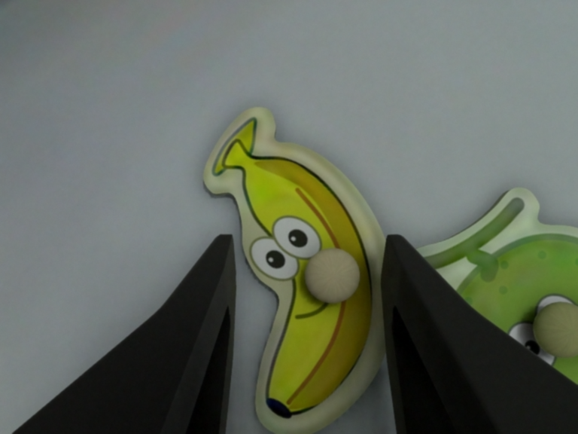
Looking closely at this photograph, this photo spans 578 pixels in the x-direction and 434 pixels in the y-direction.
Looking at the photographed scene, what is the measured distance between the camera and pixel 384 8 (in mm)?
148

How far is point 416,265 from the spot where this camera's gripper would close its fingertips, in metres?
0.028

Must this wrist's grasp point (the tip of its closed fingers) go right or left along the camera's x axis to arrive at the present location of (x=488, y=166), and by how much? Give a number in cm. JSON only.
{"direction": "right", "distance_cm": 4.4}

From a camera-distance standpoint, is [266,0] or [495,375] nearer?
[495,375]

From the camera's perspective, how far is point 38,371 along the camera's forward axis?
0.141 meters

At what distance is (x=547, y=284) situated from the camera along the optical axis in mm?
139

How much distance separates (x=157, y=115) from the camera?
0.146 m

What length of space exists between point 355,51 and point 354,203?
38 mm

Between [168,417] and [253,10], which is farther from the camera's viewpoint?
[253,10]

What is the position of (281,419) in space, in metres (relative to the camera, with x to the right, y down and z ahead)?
(-0.002, 0.046, 0.136)

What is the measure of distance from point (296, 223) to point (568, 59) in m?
0.078

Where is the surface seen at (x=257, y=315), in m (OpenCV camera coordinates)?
(-0.007, 0.023, 0.142)

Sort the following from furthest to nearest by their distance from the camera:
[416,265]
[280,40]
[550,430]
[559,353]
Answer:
1. [280,40]
2. [559,353]
3. [416,265]
4. [550,430]

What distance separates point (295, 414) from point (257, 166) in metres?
0.058

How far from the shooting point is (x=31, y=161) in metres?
0.145

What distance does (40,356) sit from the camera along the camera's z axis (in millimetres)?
141

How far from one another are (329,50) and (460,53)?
32mm

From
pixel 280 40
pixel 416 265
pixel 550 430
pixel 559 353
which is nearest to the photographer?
pixel 550 430

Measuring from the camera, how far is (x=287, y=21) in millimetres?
148

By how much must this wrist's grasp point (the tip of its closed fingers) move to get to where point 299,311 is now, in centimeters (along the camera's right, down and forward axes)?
(-0.2, 1.4, 1.2)

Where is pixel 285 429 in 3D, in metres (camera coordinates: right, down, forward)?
(-0.001, 0.048, 0.136)

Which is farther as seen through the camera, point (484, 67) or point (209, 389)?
point (484, 67)

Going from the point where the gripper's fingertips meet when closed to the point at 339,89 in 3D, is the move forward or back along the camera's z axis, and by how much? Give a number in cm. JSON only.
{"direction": "forward", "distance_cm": 2.0}

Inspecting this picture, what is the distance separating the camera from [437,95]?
147mm

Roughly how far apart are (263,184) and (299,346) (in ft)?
0.125

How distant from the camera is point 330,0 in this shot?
149mm

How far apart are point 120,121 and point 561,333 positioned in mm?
111
